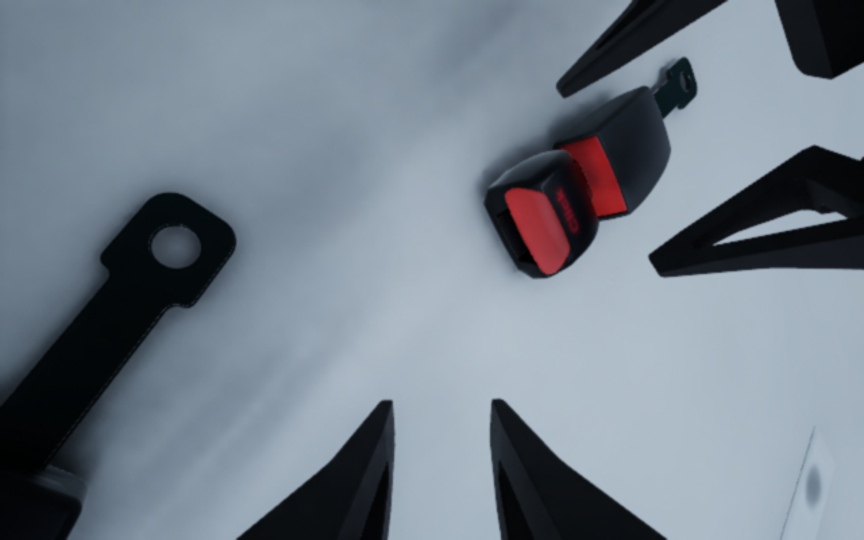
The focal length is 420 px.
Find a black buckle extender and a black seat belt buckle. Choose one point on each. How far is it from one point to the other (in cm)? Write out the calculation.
Black buckle extender: pixel (517, 204), depth ≈ 18.7 cm
Black seat belt buckle: pixel (614, 143), depth ≈ 20.6 cm
Gap across the image ≈ 6.1 cm
Depth gap = 20.6 - 18.7 = 1.9 cm
Total distance = sqrt(gap across the image^2 + depth gap^2) = sqrt(6.1^2 + 1.9^2) = 6.4 cm
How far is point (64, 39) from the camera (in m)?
0.124
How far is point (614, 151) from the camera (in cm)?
20.5
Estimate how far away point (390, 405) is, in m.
0.104
